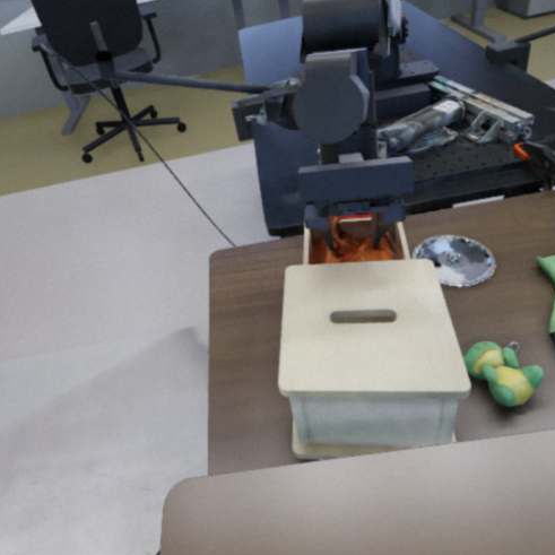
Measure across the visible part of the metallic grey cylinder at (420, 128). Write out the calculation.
True span ~ 7.1 cm
Edges: (413, 114), (431, 150)
Span in the image = sqrt((431 - 413)**2 + (150 - 114)**2) = 40 px
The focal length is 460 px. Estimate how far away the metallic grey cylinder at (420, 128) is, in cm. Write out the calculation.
Depth = focal length * true span / span in the image = 460 * 7.1 / 40 = 81.7 cm
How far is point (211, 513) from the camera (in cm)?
29.8
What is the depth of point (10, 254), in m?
2.143
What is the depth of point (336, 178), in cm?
37.8
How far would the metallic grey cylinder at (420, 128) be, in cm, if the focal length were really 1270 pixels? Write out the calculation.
Depth = focal length * true span / span in the image = 1270 * 7.1 / 40 = 225.4 cm
